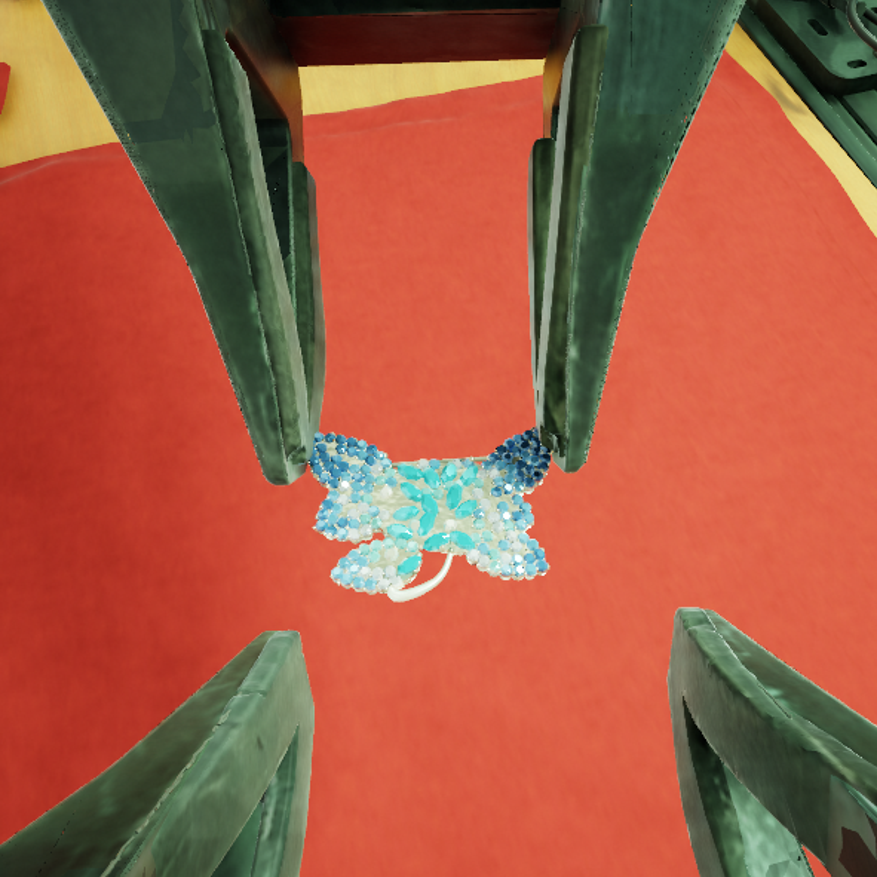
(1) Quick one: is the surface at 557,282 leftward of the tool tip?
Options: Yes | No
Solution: No
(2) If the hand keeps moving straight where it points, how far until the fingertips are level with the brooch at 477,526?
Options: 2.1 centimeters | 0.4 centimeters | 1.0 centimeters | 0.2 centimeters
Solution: 2.1 centimeters
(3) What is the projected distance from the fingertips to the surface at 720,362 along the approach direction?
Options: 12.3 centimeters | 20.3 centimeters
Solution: 20.3 centimeters
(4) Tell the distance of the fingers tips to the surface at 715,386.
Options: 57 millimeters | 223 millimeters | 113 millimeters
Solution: 223 millimeters
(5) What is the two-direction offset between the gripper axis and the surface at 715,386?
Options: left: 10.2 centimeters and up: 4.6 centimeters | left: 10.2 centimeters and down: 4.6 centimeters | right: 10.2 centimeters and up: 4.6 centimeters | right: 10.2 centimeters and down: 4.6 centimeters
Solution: right: 10.2 centimeters and down: 4.6 centimeters
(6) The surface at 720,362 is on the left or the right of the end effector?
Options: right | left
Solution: right
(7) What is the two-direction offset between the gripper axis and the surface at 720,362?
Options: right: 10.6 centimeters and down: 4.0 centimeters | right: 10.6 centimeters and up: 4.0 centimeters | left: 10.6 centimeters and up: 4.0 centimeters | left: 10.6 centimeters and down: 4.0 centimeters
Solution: right: 10.6 centimeters and down: 4.0 centimeters
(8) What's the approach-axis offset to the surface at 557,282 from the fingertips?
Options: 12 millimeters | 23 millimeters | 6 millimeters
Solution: 23 millimeters
